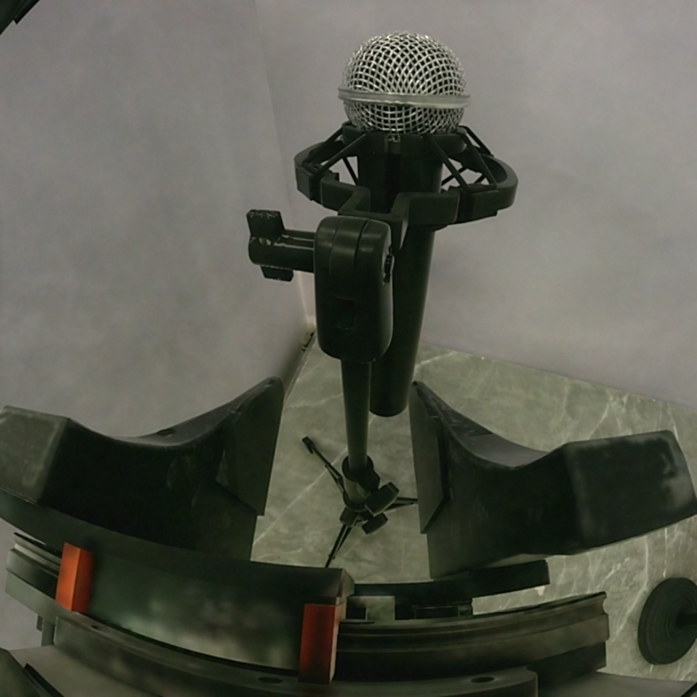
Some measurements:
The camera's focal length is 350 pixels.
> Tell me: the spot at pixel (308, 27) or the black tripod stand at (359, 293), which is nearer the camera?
the black tripod stand at (359, 293)
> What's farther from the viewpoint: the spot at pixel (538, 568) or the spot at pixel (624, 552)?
the spot at pixel (624, 552)
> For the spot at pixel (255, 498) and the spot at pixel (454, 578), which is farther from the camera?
the spot at pixel (255, 498)
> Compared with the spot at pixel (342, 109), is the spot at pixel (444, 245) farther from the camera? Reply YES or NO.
YES
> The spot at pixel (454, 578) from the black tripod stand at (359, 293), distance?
7.7 centimetres
